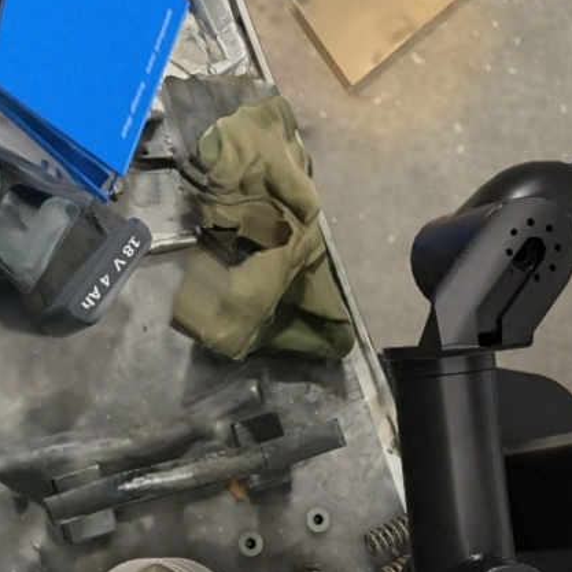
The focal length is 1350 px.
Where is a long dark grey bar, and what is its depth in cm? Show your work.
Position in the image: (265, 445)
Edge pixels: (48, 516), (340, 424)
Span in pixels = sqrt((340 - 48)^2 + (516 - 424)^2) = 306 px
Real span ≈ 28.5 cm
Distance from the camera = focal length * real span / span in pixels = 1350 * 28.5 / 306 = 125.7 cm
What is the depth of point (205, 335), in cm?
134.2
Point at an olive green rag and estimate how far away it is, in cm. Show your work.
Position in the image: (248, 180)
Edge pixels: (213, 123), (270, 351)
Span in pixels = sqrt((270 - 213)^2 + (351 - 123)^2) = 235 px
Real span ≈ 23.6 cm
Distance from the camera = focal length * real span / span in pixels = 1350 * 23.6 / 235 = 135.6 cm
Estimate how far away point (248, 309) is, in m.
1.333
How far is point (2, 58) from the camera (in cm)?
123.3
